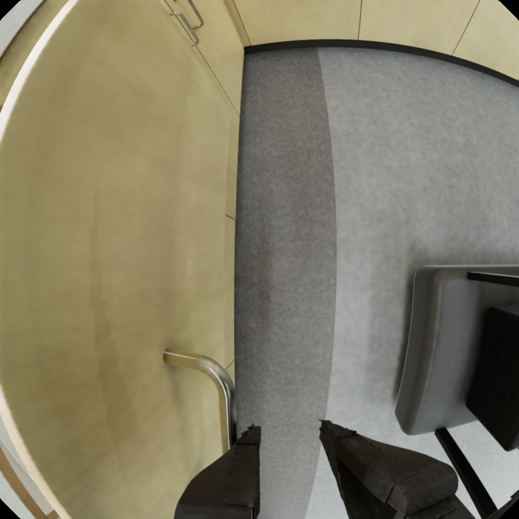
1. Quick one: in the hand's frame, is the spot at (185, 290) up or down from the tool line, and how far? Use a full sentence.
The up/down offset of the spot at (185, 290) from the tool axis, in gripper coordinates, is 74 millimetres up.
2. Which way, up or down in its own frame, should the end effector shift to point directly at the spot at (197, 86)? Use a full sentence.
To aim directly at the spot at (197, 86), the end effector must shift, in its own frame, up.
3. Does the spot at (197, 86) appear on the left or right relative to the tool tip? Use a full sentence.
Measured against the claw, the spot at (197, 86) lies left.
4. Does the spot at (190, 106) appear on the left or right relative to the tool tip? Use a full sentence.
Measured against the claw, the spot at (190, 106) lies left.
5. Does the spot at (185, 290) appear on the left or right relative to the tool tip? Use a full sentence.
Measured against the claw, the spot at (185, 290) lies left.
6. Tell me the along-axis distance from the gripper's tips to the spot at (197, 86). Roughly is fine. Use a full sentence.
The approach-axis offset between the TCP and the spot at (197, 86) is 1 centimetre.
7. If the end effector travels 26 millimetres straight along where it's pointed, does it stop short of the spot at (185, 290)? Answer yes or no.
No.
